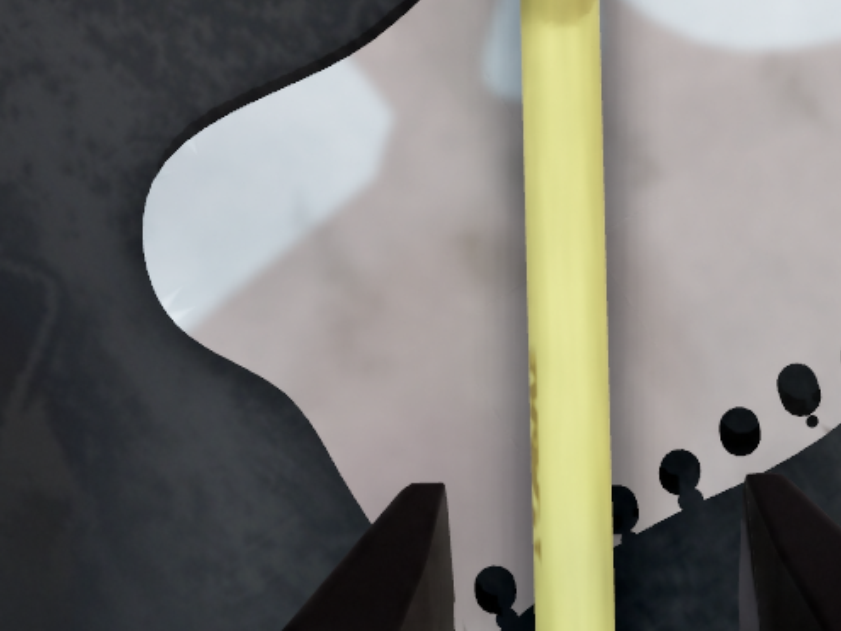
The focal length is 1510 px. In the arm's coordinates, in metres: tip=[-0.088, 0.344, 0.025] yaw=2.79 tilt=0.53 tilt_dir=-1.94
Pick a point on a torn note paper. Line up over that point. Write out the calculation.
Torn note paper: pixel (778, 87)
Going straight down, the gripper lands at: (581, 453)
Offset right in the picture ~ 0.025 m
Offset up in the picture ~ 0.041 m
Picture right, in the arm's axes = (cos(yaw), sin(yaw)) = (cos(2.79), sin(2.79)) = (-0.939, 0.344)
Picture up, in the arm's axes = (-sin(yaw), cos(yaw)) = (-0.344, -0.939)
Move = offset right * picture right + offset up * picture up = 0.025 * (-0.939, 0.344) + 0.041 * (-0.344, -0.939) = (-0.038, -0.030) m
Target = tip + move = (-0.088, 0.344) + (-0.038, -0.030) = (-0.126, 0.314) m
Length of the move = sqrt((-0.038)**2 + (-0.030)**2) = 0.048 m
Lined up to begin with (within 0.02 m)? 0.048 >= 0.02, so no
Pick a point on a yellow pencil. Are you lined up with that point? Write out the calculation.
Yellow pencil: pixel (578, 145)
Going straight down, the gripper lands at: (581, 453)
Offset right in the picture ~ 0.000 m
Offset up in the picture ~ 0.034 m
Picture right, in the arm's axes = (cos(yaw), sin(yaw)) = (cos(2.79), sin(2.79)) = (-0.939, 0.344)
Picture up, in the arm's axes = (-sin(yaw), cos(yaw)) = (-0.344, -0.939)
Move = offset right * picture right + offset up * picture up = 0.000 * (-0.939, 0.344) + 0.034 * (-0.344, -0.939) = (-0.012, -0.032) m
Target = tip + move = (-0.088, 0.344) + (-0.012, -0.032) = (-0.100, 0.312) m
Length of the move = sqrt((-0.012)**2 + (-0.032)**2) = 0.034 m
Lined up (within 0.02 m)? 0.034 >= 0.02, so no
